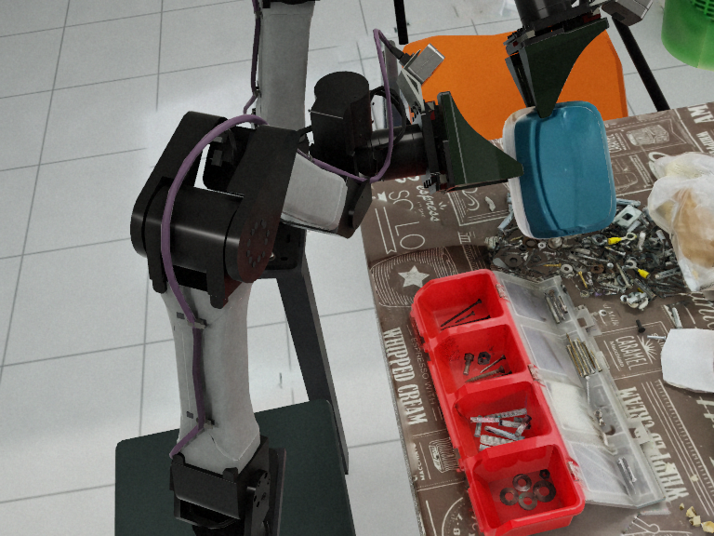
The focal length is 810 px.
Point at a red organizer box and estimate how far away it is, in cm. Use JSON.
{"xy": [579, 435], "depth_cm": 86.1}
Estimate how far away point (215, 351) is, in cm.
64.5
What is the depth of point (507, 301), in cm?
95.6
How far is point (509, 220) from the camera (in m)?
1.085
